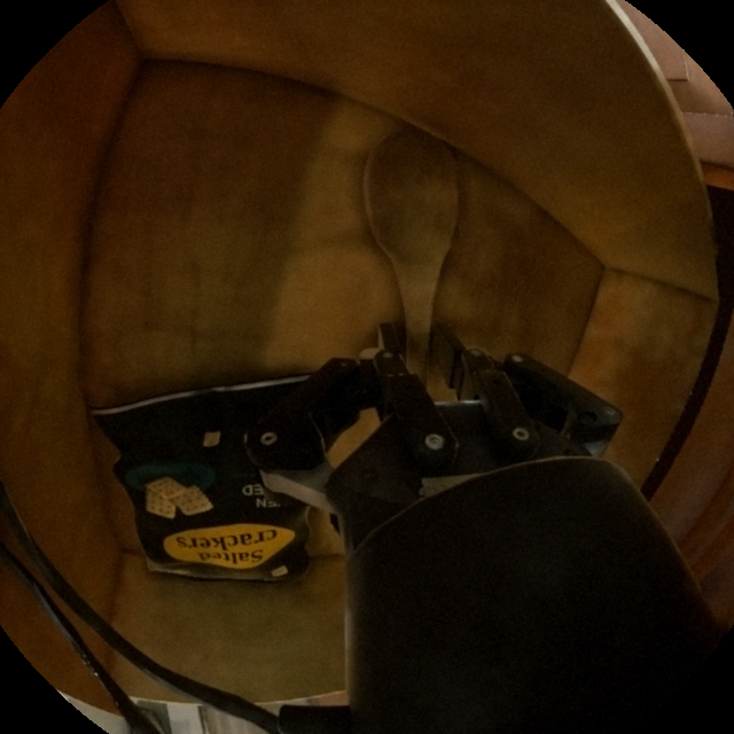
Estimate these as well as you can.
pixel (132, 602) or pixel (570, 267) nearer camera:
pixel (132, 602)
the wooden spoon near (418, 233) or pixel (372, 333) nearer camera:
the wooden spoon near (418, 233)
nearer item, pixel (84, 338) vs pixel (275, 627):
pixel (84, 338)
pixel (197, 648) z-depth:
121 mm
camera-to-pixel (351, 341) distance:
169 mm
